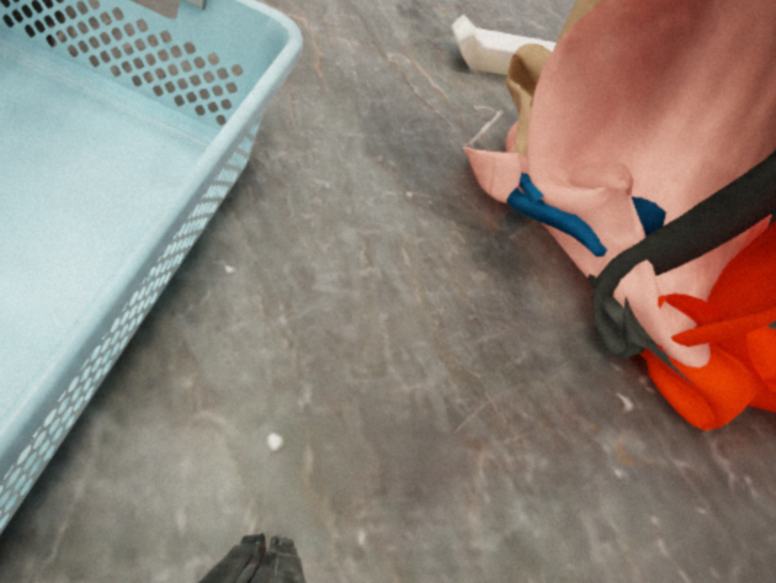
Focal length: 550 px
[request] Q: lateral offset of the spot at 452,357 from the end effector's fingertips. (Unit: mm) Return JSON. Count right as positive.
[reply] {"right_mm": 87}
[request] The spot at 399,330 is how far from the camera? (Unit: mm) Return JSON.
[reply] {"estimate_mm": 306}
[request] How far do I shift left or right to line up with the spot at 399,330? (Unit: mm) Return JSON. Use signs: + is right.
[reply] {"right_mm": 58}
